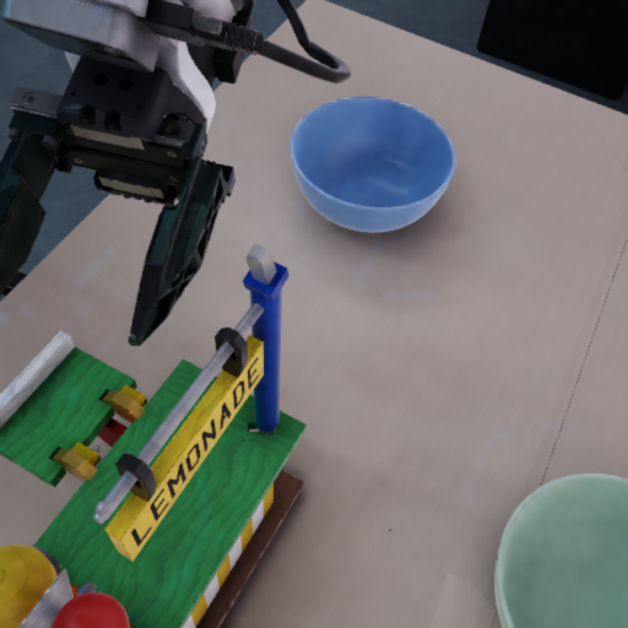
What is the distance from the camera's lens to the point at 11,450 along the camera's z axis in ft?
1.21

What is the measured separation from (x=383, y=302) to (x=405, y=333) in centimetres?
3.1

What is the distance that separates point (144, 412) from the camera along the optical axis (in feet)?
1.26

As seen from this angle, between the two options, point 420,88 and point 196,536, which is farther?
point 420,88

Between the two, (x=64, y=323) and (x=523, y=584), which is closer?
(x=523, y=584)

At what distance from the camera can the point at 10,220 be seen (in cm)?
27.0

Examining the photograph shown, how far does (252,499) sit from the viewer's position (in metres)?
0.36

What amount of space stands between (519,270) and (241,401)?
0.33 m

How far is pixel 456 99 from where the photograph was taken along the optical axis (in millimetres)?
687

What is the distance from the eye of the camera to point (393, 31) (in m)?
0.75

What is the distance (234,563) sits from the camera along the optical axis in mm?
408

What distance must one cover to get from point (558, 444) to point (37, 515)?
1.115ft

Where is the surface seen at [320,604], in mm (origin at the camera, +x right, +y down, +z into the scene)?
(4, 169, 408)

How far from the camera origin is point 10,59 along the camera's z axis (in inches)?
75.36

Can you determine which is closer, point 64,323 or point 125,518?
point 125,518

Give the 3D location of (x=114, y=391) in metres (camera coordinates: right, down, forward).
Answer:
(-0.109, 0.043, 0.384)
